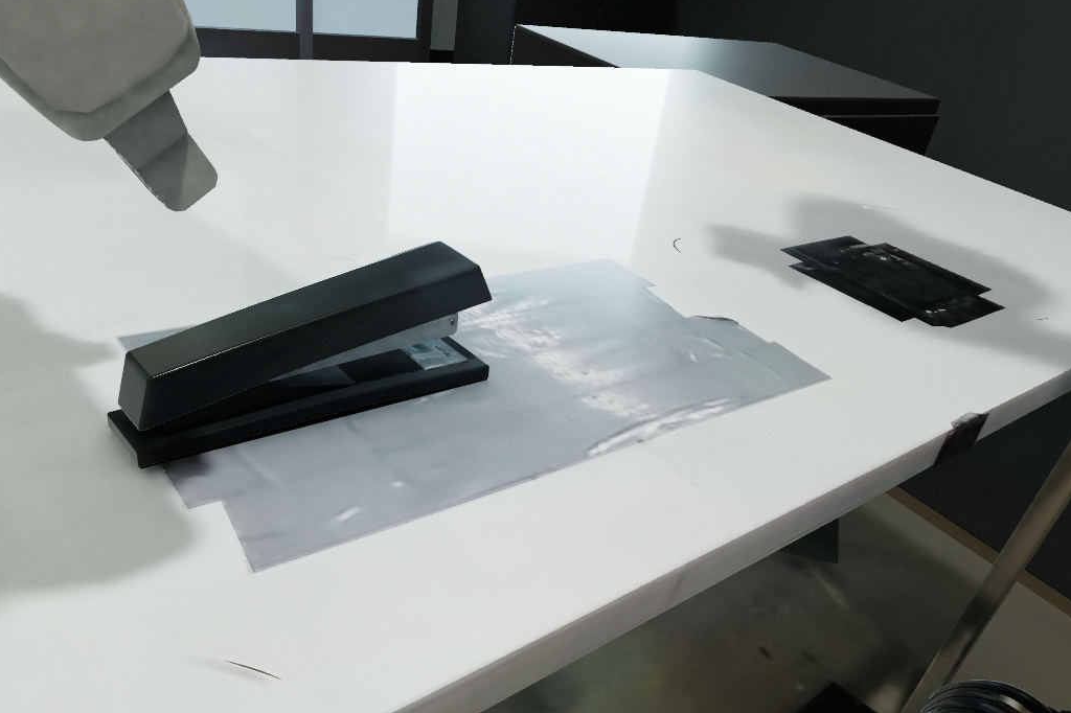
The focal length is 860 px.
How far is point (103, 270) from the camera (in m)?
0.456
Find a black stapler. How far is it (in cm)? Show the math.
Position in the image: (326, 373)
Opposite edges: (118, 399), (470, 308)
Size in the image = √((470 - 118)² + (399 - 308)²) = 364 px
Actual size ≈ 15.2 cm
Depth = focal length · actual size / size in the image = 860 · 15.2 / 364 = 35.9 cm
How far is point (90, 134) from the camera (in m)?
0.185
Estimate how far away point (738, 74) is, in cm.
169.5
